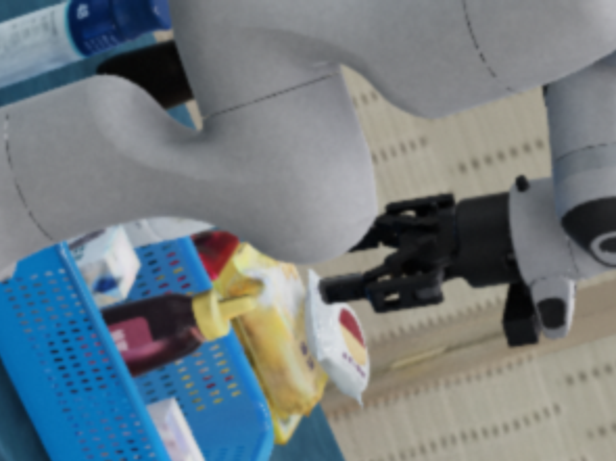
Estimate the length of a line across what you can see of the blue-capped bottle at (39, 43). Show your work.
Real size ≈ 5.0 cm
Edges: (29, 12), (49, 70)
Size in the image = √((49 - 29)² + (70 - 12)²) = 61 px
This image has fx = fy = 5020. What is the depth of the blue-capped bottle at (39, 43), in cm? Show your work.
Depth = focal length × real size / size in the image = 5020 × 5.0 / 61 = 411.5 cm
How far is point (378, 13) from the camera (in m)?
3.606
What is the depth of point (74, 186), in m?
3.705
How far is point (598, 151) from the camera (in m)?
3.966
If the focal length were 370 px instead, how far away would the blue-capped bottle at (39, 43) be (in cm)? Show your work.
Depth = focal length × real size / size in the image = 370 × 5.0 / 61 = 30.3 cm
